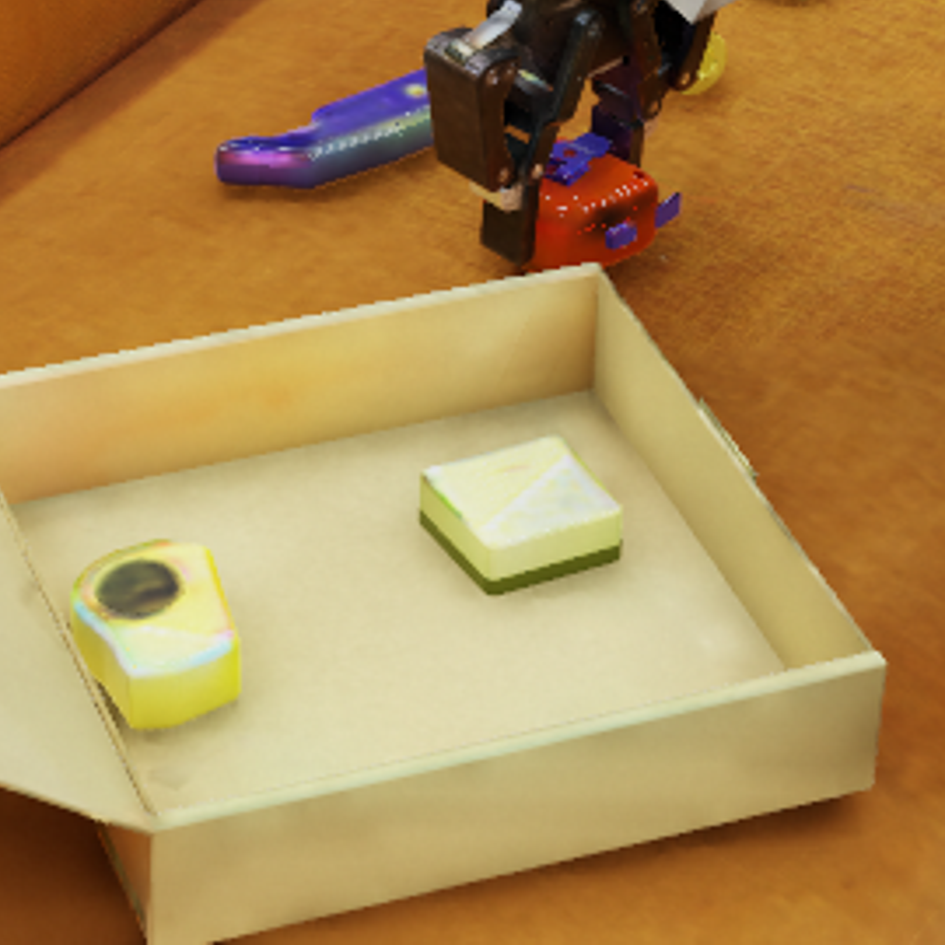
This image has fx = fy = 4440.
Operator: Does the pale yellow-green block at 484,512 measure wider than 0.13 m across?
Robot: No.
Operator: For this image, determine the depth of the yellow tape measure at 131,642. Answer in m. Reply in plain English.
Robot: I'd estimate 1.42 m.
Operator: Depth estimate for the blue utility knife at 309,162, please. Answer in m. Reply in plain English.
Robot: The depth is 1.70 m.
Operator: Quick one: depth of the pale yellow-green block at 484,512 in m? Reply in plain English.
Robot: It's roughly 1.49 m from the lens.
